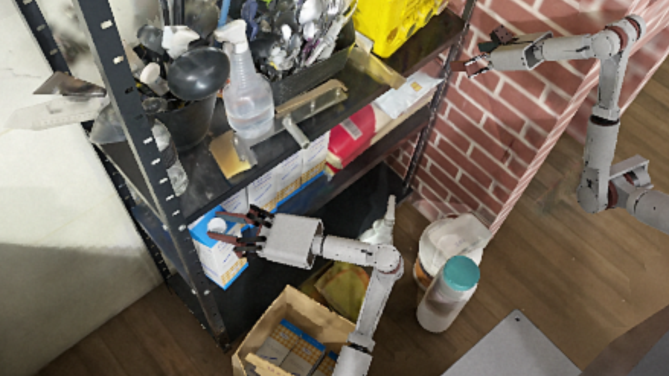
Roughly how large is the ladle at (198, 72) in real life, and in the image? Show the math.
Real size ≈ 9.3 cm
Edge pixels: (176, 95), (221, 50)
Size in the image = √((221 - 176)² + (95 - 50)²) = 64 px
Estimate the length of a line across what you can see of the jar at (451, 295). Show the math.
Real size ≈ 10.3 cm
Edge pixels: (431, 283), (465, 304)
Size in the image = √((465 - 431)² + (304 - 283)²) = 40 px
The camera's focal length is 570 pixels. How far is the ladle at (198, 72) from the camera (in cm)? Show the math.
Depth = focal length × real size / size in the image = 570 × 9.3 / 64 = 82.8 cm
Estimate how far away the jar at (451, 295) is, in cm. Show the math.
Depth = focal length × real size / size in the image = 570 × 10.3 / 40 = 146.8 cm
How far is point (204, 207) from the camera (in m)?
0.99
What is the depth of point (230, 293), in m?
1.66
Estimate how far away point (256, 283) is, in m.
1.68
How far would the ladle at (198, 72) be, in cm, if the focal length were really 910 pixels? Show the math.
Depth = focal length × real size / size in the image = 910 × 9.3 / 64 = 132.2 cm
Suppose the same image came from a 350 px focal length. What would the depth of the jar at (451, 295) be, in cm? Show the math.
Depth = focal length × real size / size in the image = 350 × 10.3 / 40 = 90.1 cm
